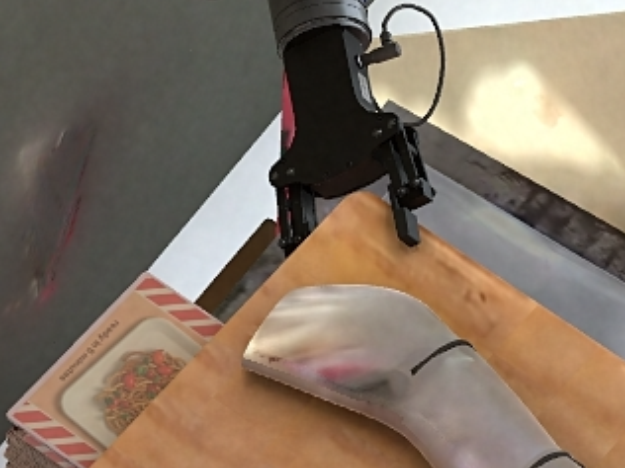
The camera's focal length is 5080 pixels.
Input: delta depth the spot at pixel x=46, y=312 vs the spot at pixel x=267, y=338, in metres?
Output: 1.22
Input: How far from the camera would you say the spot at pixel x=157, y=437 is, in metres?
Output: 2.90
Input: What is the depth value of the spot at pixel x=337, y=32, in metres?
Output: 3.02
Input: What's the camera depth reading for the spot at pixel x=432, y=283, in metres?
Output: 2.95
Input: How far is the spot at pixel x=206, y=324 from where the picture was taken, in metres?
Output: 2.97
